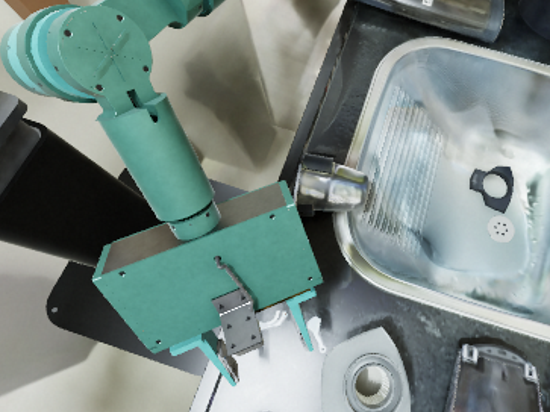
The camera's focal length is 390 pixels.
> how far away is the grey plate @ <500, 205> from the camera in this shot
Approximately 69.0cm
> how far away is the translucent dark dust container @ <491, 380> from the camera in this shot
Approximately 39.5cm
> how far away is the dark stick vacuum @ <462, 0> from the camera in this shot
Approximately 57.2cm
> how far away is pixel <47, 290> from the camera in this shot
Approximately 152.0cm
> how far away is pixel <121, 208> from the camera in this shot
Approximately 71.7cm
> how far away is pixel <29, 73> from the camera in this shot
Approximately 26.5cm
> Estimate depth: pixel <165, 252>.
Approximately 30.3cm
